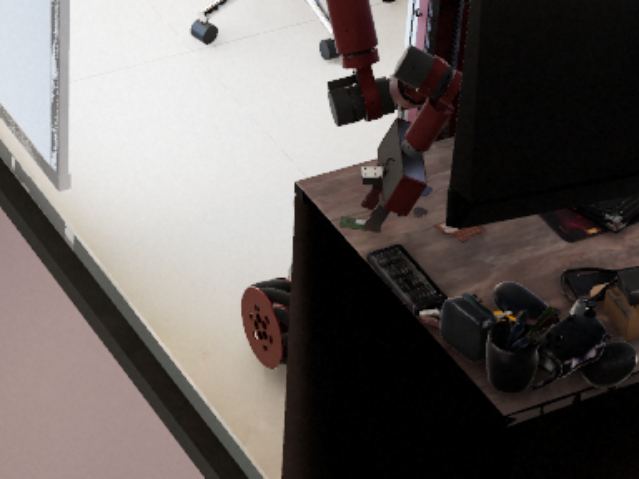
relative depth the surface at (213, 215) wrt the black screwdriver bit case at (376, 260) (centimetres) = 137
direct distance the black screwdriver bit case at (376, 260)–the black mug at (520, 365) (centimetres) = 38
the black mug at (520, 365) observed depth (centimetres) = 416
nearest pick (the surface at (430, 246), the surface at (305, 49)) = surface at (430, 246)
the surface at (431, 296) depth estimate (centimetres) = 436
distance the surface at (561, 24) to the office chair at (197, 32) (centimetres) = 240
